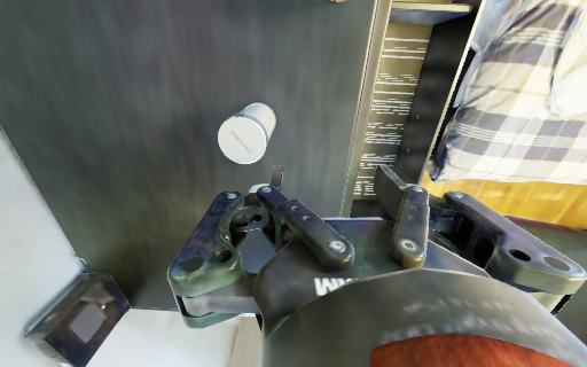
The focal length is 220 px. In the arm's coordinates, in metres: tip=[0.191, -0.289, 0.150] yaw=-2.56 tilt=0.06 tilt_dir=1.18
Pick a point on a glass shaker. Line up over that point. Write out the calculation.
Glass shaker: at (258, 110)
Spot straight below the gripper: (317, 131)
Error right in the image ~ -0.067 m
Error up in the image ~ 0.035 m
Image right, in the arm's axes = (cos(yaw), sin(yaw)) = (cos(-2.56), sin(-2.56)) = (-0.836, -0.549)
Image up, in the arm's axes = (-sin(yaw), cos(yaw)) = (0.549, -0.836)
Move = error right * image right + error up * image up = -0.067 * (-0.836, -0.549) + 0.035 * (0.549, -0.836) = (0.075, 0.008) m
New position = tip + move = (0.191, -0.289) + (0.075, 0.008) = (0.266, -0.281) m
Distance to move = sqrt(0.075**2 + 0.008**2) = 0.075 m
Already lined up (within 0.02 m)? 0.075 >= 0.02, so no
